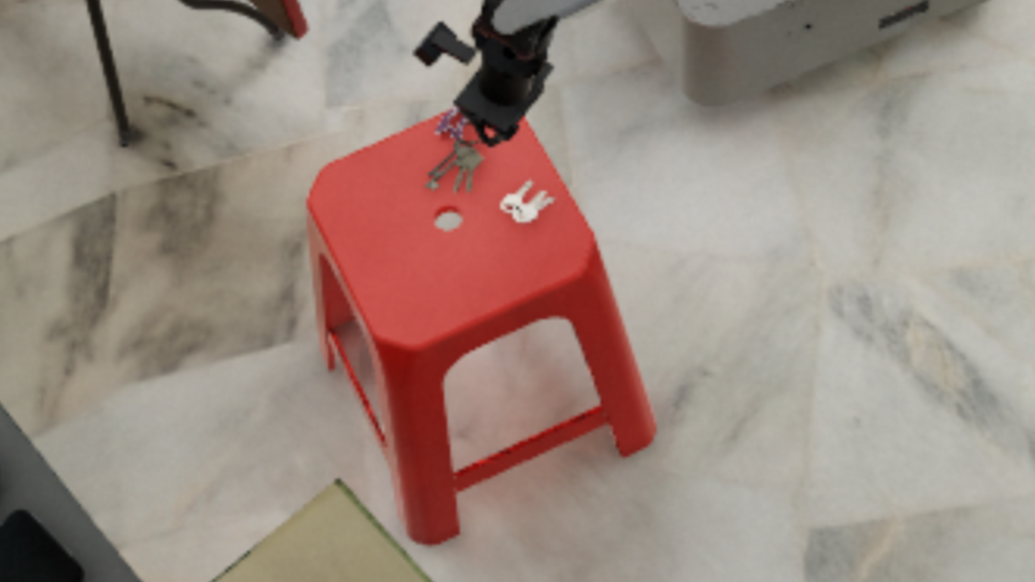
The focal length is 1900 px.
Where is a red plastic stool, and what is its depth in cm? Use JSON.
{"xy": [401, 317], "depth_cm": 213.6}
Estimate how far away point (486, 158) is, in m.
2.228
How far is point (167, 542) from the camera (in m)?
2.523
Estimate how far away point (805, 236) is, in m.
2.613
